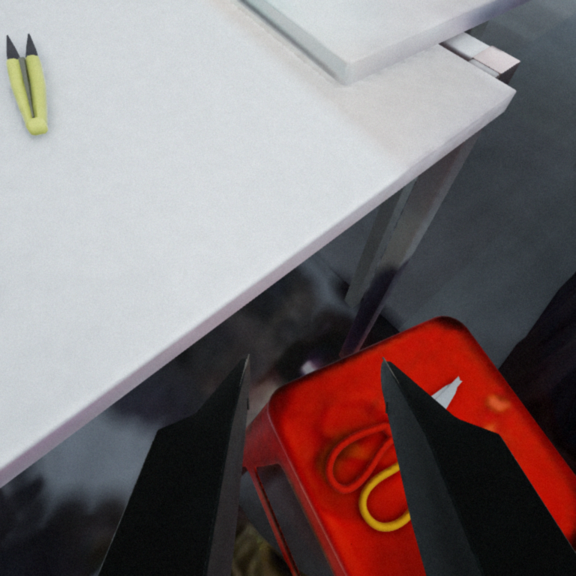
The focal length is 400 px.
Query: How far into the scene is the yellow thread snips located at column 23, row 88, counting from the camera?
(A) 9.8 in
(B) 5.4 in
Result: A
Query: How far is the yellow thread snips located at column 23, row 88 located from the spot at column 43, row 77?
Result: 0.7 in.
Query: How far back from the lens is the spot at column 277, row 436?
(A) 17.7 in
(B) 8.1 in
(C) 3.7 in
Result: A
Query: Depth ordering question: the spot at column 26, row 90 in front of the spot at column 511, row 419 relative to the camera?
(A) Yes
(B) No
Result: A
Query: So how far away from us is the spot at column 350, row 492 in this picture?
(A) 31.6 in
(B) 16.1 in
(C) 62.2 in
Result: B
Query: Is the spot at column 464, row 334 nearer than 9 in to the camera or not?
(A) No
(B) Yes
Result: A
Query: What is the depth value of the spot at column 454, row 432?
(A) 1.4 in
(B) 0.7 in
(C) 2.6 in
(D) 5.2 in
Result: C
